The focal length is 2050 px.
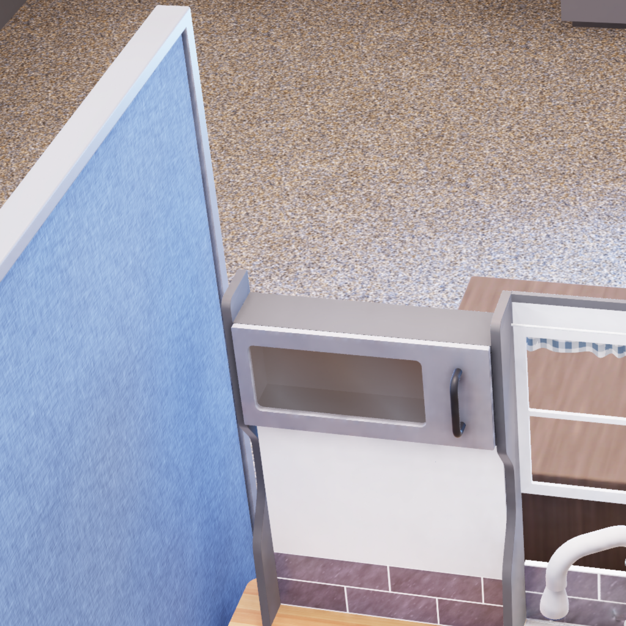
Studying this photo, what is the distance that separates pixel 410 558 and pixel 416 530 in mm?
51

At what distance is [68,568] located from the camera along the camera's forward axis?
2316 mm

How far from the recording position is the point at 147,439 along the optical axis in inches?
99.29

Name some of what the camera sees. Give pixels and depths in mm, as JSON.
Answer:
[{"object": "tap spout", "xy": [576, 549], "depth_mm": 2488}, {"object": "microwave door", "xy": [269, 367], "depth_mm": 2527}]

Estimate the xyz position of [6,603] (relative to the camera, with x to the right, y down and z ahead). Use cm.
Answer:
(-32.3, 30.6, 216.0)

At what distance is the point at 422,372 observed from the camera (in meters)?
2.460

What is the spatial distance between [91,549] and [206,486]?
39.3 centimetres

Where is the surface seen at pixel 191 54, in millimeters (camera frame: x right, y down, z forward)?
(-151, -321, 2543)

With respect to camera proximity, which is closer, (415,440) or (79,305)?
(79,305)

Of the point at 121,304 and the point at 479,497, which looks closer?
the point at 121,304

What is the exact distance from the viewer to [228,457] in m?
2.829

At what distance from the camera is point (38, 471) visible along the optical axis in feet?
7.254

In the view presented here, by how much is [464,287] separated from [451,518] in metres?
1.778

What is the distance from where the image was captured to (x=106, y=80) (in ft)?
7.804

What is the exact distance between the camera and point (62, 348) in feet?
7.366

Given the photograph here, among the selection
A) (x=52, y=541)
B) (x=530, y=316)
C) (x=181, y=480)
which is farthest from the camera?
(x=181, y=480)

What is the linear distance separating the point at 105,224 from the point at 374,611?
0.738m

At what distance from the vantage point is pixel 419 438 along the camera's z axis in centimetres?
252.0
